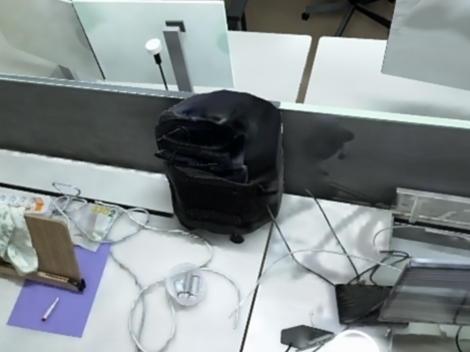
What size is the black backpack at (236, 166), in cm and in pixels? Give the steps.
True size ≈ 38.5 cm
Edge pixels: (163, 166), (283, 166)
Apparent size = 283 - 163 = 120 px
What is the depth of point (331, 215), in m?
1.473
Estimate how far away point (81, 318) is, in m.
1.401
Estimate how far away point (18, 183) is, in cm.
174.5
